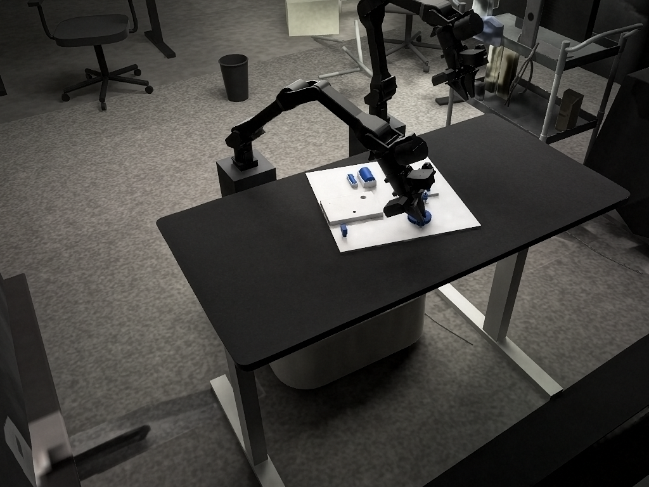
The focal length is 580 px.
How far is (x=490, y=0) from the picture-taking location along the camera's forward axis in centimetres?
265.1

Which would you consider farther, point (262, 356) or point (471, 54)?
point (471, 54)

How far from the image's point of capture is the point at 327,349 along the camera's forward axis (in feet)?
6.550

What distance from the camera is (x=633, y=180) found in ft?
8.370

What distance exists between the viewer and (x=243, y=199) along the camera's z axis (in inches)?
64.59

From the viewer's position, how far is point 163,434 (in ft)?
6.633

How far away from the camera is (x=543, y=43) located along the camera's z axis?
2.610m

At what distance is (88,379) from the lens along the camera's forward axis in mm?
2215

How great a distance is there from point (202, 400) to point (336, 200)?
1005 mm

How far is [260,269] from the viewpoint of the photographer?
4.611 ft

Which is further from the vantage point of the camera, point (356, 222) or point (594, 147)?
point (594, 147)

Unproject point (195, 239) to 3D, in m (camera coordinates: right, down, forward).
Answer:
(-0.337, -0.011, 1.505)

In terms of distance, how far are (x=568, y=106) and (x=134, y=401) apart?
2.228m

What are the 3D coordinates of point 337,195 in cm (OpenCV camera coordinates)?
(3.7, -13.6, 163.2)

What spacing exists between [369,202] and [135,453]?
3.925 feet

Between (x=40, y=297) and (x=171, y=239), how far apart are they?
1402mm

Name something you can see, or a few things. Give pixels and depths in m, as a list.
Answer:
- dark box [569, 110]: 2.610 m

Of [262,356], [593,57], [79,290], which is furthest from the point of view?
[79,290]
